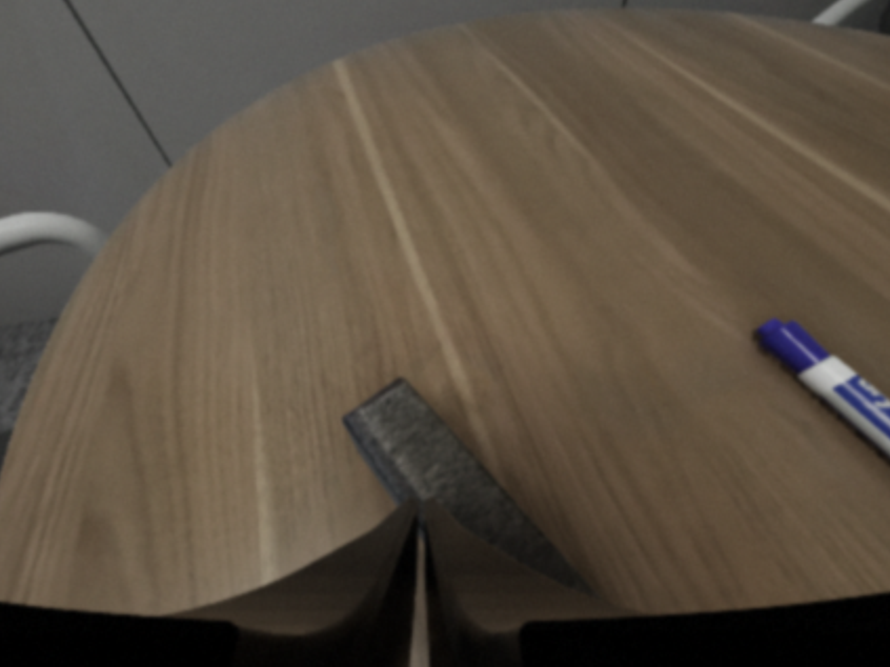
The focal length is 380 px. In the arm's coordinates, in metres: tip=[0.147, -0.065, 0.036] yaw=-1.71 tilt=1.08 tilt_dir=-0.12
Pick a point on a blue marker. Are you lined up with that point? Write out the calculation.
Blue marker: at (878, 415)
Spot straight below the gripper: (424, 521)
Error right in the picture: about 0.205 m
Error up in the picture: about 0.049 m
Picture right, in the arm's axes = (cos(yaw), sin(yaw)) = (cos(-1.71), sin(-1.71)) = (-0.139, -0.990)
Picture up, in the arm's axes = (-sin(yaw), cos(yaw)) = (0.990, -0.139)
Move = error right * picture right + error up * picture up = 0.205 * (-0.139, -0.990) + 0.049 * (0.990, -0.139) = (0.020, -0.210) m
Goal = tip + move = (0.147, -0.065) + (0.020, -0.210) = (0.167, -0.275) m
Length of the move = sqrt(0.020^2 + (-0.210)^2) = 0.211 m
Lined up (within 0.02 m)? 0.211 >= 0.02, so no
